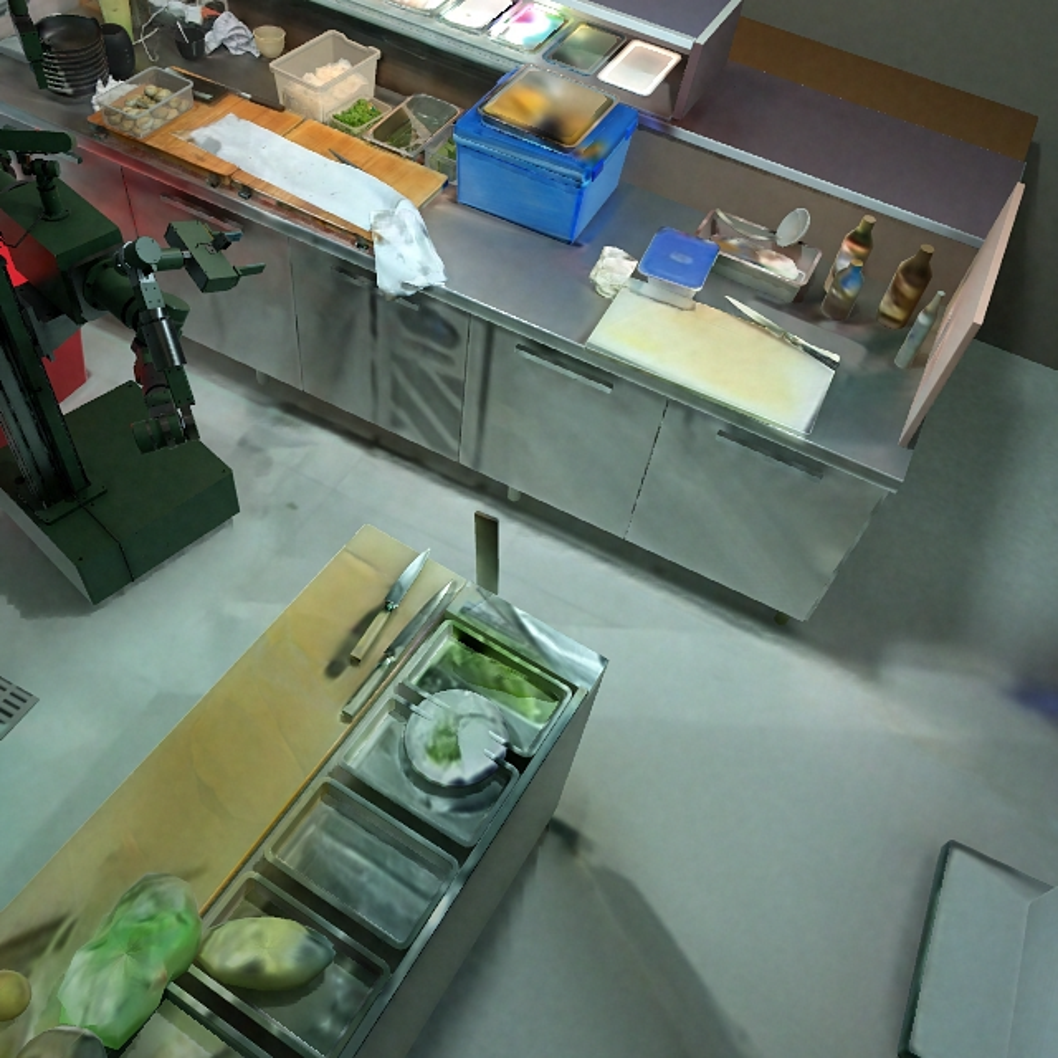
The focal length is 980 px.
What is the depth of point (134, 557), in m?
2.779
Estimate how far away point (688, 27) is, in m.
2.713
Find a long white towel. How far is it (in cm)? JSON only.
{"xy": [405, 255], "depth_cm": 264.6}
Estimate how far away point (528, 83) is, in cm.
274.4
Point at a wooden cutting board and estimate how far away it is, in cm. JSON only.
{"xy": [328, 138], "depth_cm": 289.7}
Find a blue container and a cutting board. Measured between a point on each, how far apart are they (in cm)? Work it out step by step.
Blue container: pixel (557, 204), depth: about 268.0 cm
Cutting board: pixel (764, 394), depth: about 246.7 cm
Difference in the image plane: about 75.5 cm
Depth difference = 268.0 - 246.7 = 21.3 cm
Total distance = sqrt(difference in the image plane^2 + depth difference^2) = sqrt(75.5^2 + 21.3^2) = 78.4 cm
